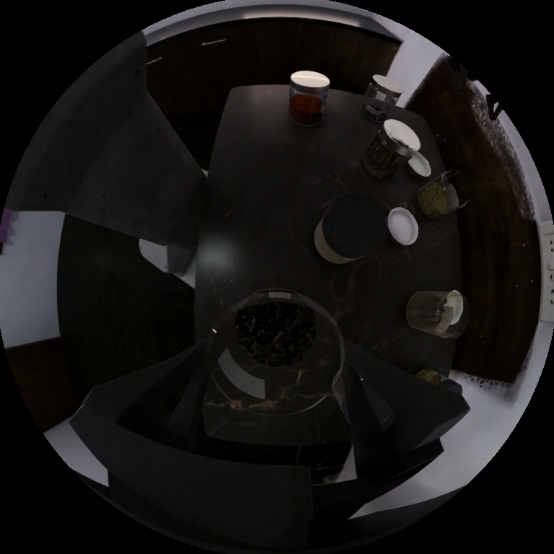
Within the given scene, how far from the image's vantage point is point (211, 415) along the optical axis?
12.71 inches

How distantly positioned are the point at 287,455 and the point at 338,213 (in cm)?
163.9

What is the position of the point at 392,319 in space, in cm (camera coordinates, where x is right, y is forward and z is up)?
(22.2, 32.4, -8.1)

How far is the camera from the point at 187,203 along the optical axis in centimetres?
36.8

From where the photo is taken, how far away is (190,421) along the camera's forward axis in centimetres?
7.2

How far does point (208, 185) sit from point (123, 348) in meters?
1.456

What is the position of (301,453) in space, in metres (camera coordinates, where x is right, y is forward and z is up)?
(0.182, 1.026, -1.327)

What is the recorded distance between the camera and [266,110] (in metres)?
0.347

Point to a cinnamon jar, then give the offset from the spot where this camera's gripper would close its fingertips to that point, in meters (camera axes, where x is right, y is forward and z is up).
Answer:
[443,307], offset (0.262, 0.113, -0.005)

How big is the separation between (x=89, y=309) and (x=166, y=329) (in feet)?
3.003

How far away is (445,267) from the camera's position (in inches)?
12.76

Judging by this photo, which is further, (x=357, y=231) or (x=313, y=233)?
(x=313, y=233)

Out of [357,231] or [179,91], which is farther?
[179,91]

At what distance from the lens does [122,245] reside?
3.611ft

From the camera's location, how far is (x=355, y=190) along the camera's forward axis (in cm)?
33.5

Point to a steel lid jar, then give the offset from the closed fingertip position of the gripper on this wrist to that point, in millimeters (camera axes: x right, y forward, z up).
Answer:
(391, 162), offset (210, 160, 252)

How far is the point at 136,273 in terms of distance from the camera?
1091 millimetres

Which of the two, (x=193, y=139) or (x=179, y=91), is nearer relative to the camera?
(x=179, y=91)

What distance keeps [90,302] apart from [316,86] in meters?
1.953
